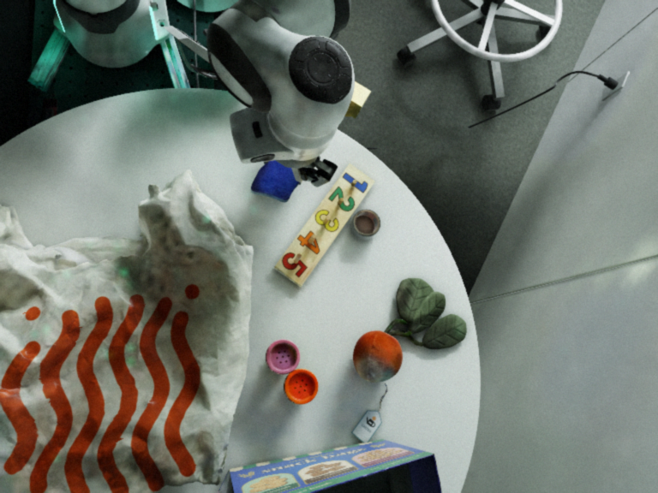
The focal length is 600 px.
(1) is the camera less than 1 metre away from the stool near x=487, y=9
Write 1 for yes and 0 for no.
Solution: 0
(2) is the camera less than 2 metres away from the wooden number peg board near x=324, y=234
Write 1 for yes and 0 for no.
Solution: 1
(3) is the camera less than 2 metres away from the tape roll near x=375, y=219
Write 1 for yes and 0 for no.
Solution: 1
